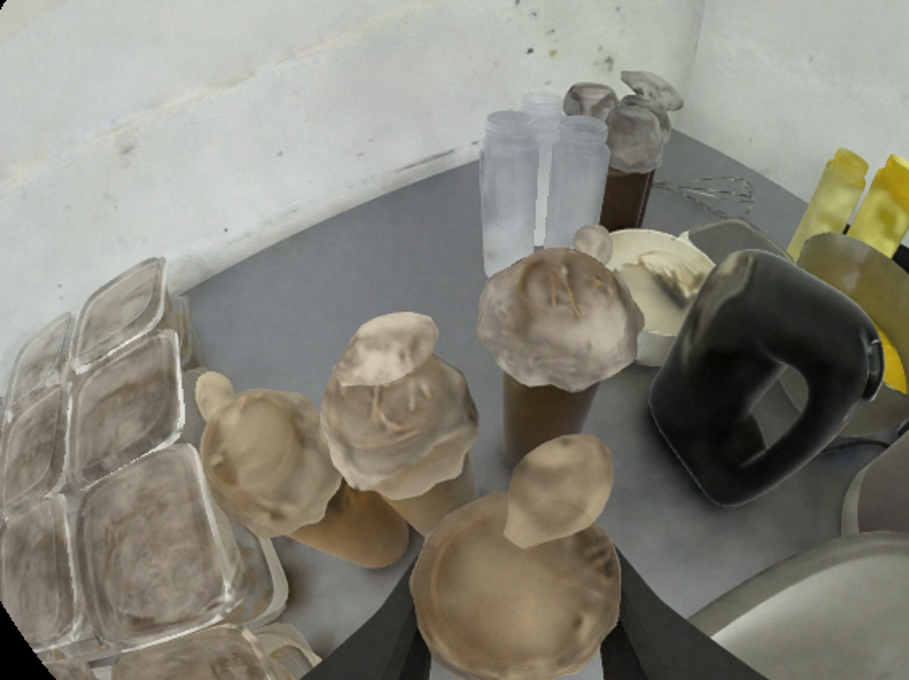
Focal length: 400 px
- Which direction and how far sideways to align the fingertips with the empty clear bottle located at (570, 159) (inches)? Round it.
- 2 in right
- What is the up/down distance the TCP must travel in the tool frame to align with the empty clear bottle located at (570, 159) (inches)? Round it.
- 4 in up
